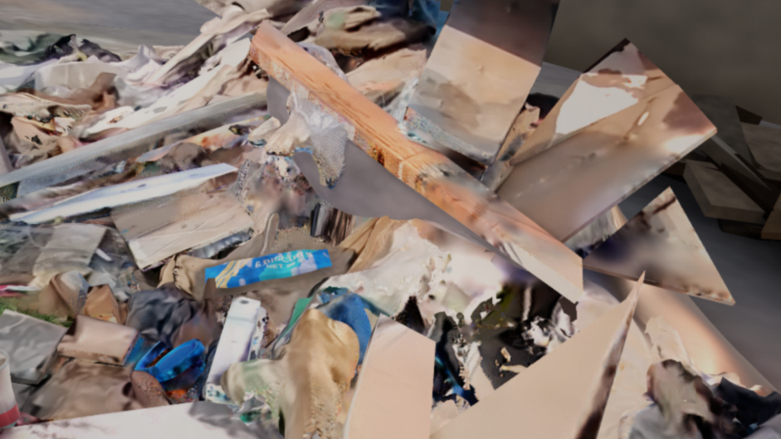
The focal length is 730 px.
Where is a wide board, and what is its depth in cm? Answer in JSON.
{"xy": [475, 48], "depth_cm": 97.0}
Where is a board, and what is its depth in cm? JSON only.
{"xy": [671, 242], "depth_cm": 86.2}
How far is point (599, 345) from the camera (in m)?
0.649
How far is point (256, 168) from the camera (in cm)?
100.0
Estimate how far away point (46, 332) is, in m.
0.818
